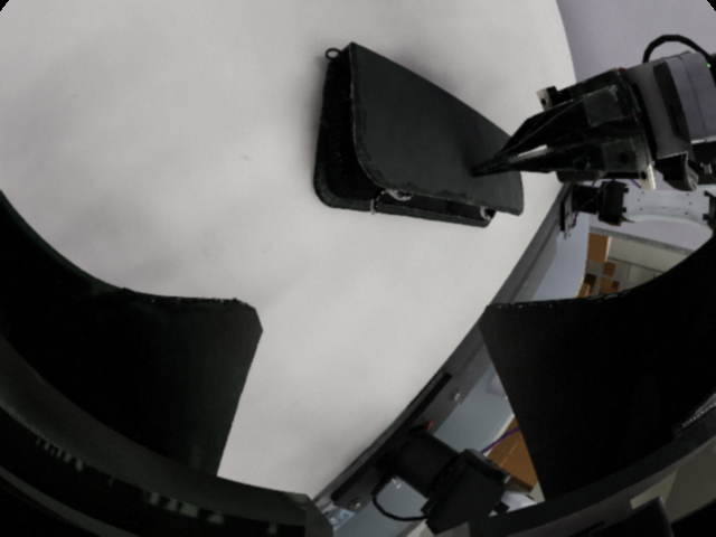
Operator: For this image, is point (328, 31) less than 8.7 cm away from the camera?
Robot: no
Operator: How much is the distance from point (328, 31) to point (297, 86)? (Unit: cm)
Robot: 4.8
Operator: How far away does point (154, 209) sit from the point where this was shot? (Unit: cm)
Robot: 12.3
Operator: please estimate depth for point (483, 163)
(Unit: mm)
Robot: 192
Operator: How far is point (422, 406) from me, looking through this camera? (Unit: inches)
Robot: 12.1
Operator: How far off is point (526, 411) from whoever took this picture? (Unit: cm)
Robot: 7.6
